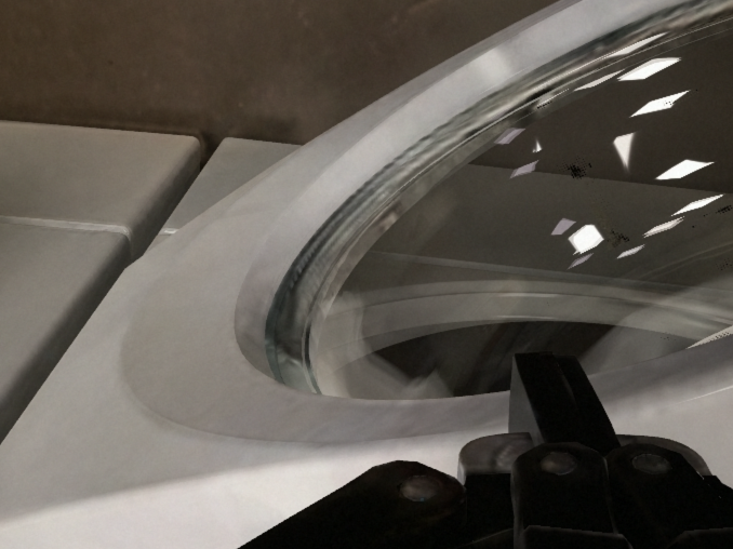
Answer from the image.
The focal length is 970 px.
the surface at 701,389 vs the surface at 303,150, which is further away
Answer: The surface at 303,150
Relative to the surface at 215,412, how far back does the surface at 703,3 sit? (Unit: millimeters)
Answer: 250 mm
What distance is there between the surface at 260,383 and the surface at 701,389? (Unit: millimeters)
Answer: 168 mm
